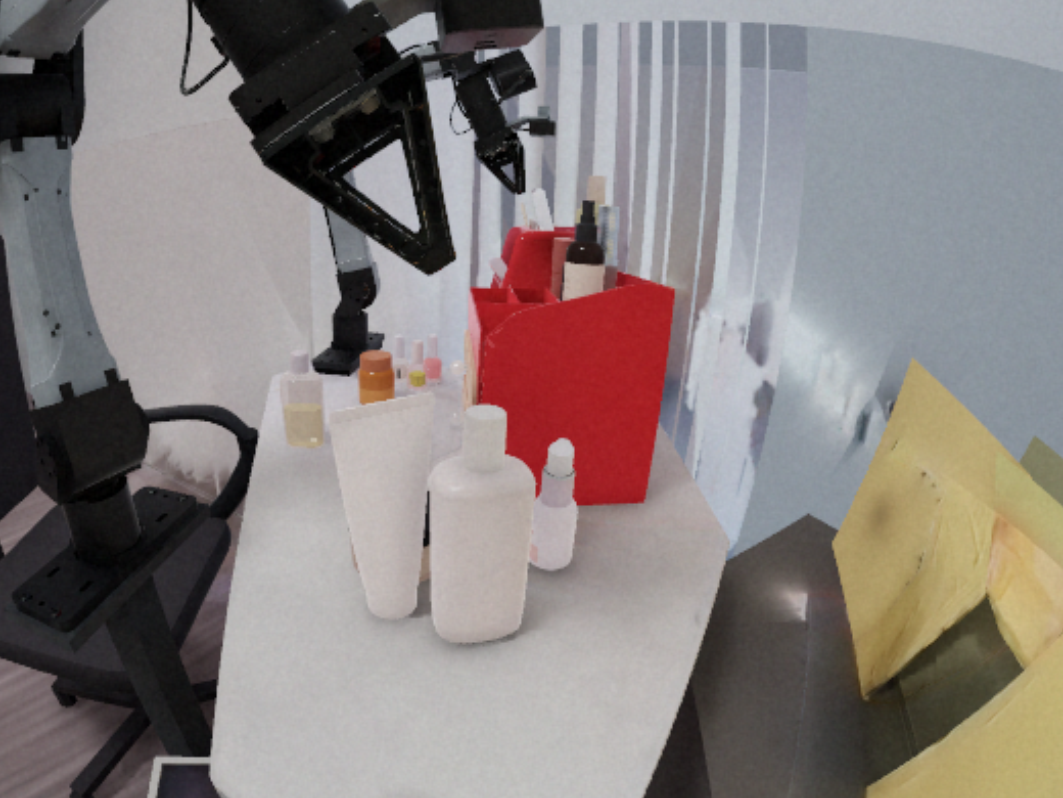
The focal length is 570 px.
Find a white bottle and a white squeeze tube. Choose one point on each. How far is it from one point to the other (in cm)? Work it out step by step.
White bottle: pixel (463, 578), depth: about 34.0 cm
White squeeze tube: pixel (391, 498), depth: about 35.9 cm
Offset across the image: about 6.7 cm
Depth offset = 35.9 - 34.0 = 1.9 cm
Straight-line distance = sqrt(offset across the image^2 + depth offset^2) = sqrt(6.7^2 + 1.9^2) = 7.0 cm
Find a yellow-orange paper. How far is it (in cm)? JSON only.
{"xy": [1023, 592], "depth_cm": 25.7}
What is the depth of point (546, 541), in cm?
43.6
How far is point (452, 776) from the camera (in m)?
0.255
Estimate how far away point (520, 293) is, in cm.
70.6
